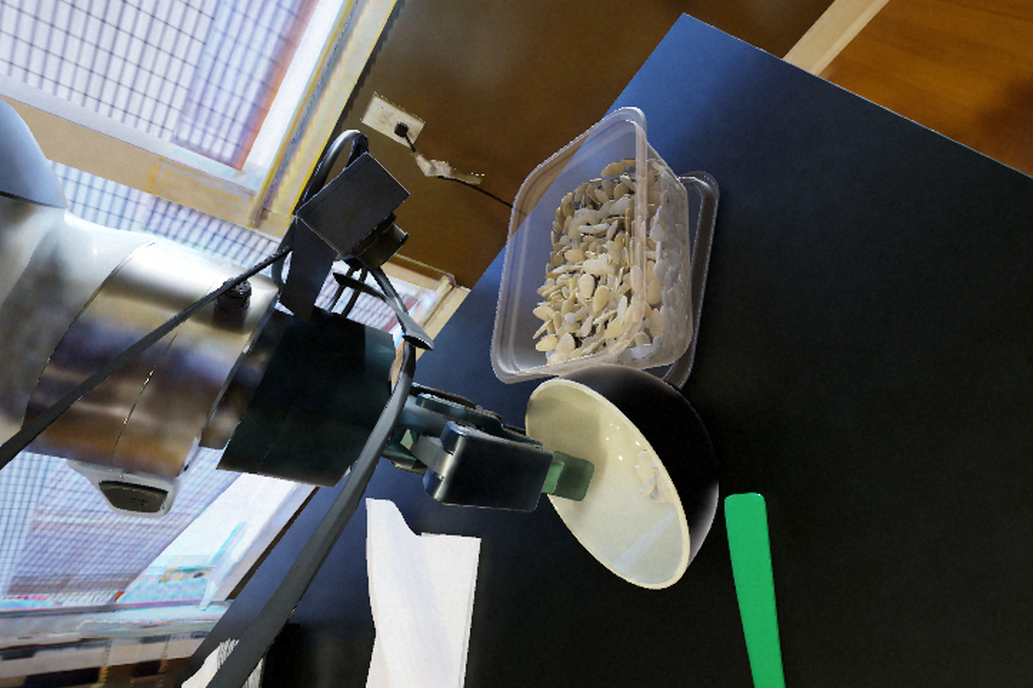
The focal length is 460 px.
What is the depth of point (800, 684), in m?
0.196
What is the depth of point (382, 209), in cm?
17.5
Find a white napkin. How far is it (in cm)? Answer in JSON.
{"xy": [439, 577], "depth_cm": 41.1}
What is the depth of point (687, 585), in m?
0.247
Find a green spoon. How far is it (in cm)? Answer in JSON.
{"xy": [746, 518], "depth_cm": 23.0}
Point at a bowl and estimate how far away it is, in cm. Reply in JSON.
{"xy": [635, 401], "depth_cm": 20.7}
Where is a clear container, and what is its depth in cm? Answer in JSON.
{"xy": [667, 273], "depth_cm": 27.8}
